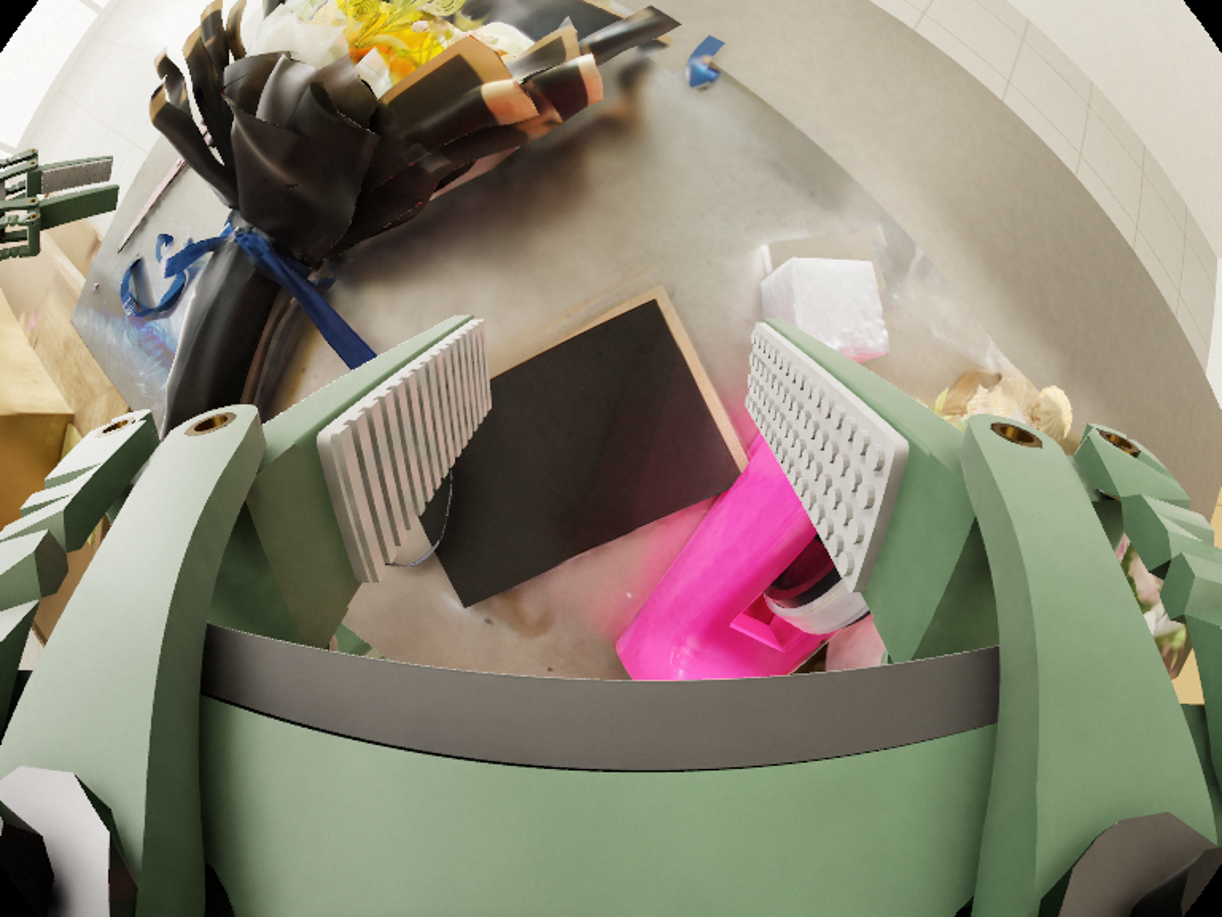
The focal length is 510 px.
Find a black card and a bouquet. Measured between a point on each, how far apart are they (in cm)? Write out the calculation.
Black card: at (608, 457), depth ≈ 27.3 cm
Bouquet: at (439, 93), depth ≈ 15.7 cm
Difference across the image ≈ 16.0 cm
Depth difference = 27.3 - 15.7 = 11.6 cm
Distance = √(difference across the image² + depth difference²) = √(16.0² + 11.6²) = 19.8 cm
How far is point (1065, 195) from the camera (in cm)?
25.6
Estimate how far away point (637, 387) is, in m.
0.271
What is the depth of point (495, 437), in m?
0.275
